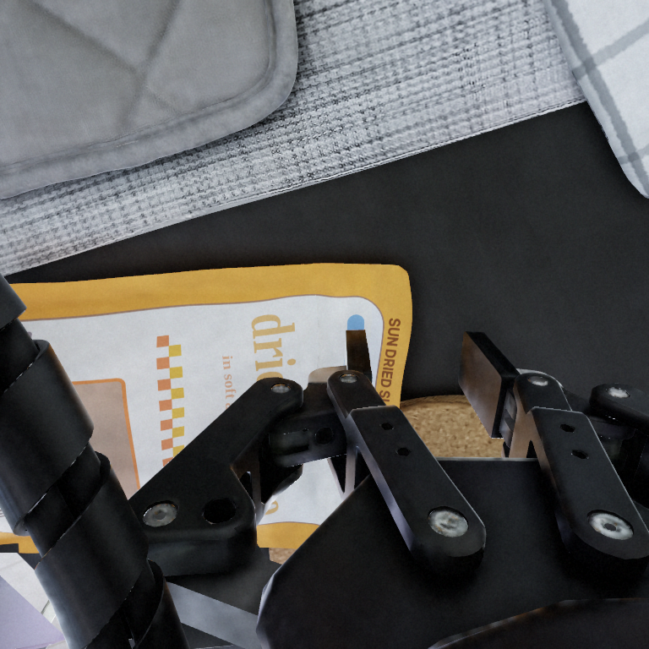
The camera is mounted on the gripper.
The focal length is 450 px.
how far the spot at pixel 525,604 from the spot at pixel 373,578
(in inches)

0.9 inches.

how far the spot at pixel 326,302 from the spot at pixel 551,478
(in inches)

4.9 inches.

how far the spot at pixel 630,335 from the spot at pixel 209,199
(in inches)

7.7 inches.

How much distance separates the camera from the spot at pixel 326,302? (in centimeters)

19.7 centimeters.

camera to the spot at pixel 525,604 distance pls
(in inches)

2.6 inches.

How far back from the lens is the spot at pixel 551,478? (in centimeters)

8.4 centimeters.

